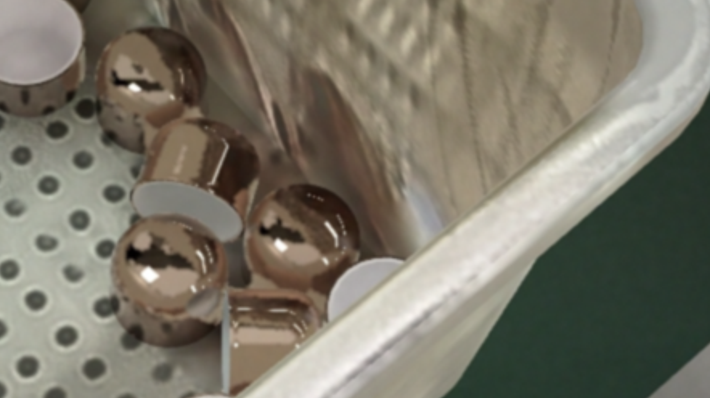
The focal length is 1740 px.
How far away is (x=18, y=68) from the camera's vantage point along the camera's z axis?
852mm

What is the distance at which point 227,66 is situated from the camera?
2.758 ft

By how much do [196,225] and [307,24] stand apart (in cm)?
10.6

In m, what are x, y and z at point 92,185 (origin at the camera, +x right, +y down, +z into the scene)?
(-0.126, -0.007, 0.830)

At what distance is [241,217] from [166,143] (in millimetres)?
48

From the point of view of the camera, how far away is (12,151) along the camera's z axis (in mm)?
834

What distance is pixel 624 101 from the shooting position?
1.761 feet

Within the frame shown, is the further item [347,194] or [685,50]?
[347,194]

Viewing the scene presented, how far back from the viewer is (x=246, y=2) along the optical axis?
0.784m

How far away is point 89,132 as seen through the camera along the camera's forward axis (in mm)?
843

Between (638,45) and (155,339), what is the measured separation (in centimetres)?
31.6

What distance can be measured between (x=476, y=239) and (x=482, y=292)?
0.016m

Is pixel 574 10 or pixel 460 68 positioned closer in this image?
pixel 574 10

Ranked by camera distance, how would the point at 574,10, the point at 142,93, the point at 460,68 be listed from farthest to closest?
the point at 142,93
the point at 460,68
the point at 574,10

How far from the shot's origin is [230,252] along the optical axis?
823 mm

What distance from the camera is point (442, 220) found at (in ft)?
2.483

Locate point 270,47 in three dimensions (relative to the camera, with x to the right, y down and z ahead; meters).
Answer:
(-0.038, -0.069, 0.791)
